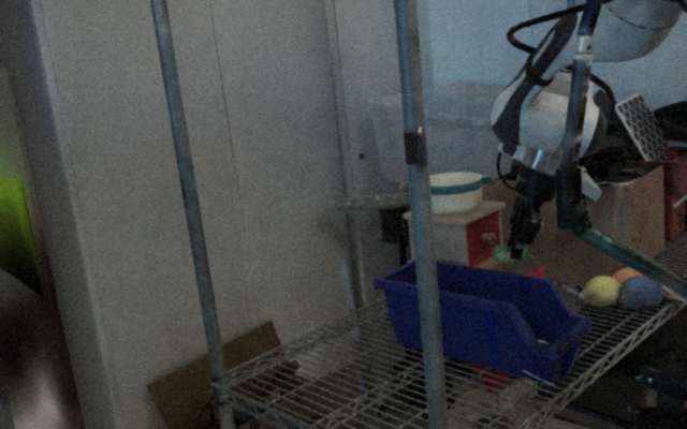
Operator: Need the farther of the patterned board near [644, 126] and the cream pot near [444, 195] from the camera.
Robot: The patterned board.
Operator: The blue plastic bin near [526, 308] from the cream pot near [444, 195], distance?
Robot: 0.9 ft.
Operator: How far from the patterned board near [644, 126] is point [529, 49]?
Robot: 2.9 ft.
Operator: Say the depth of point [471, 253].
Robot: 4.5 ft.
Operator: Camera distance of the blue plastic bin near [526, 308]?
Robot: 4.2 ft.
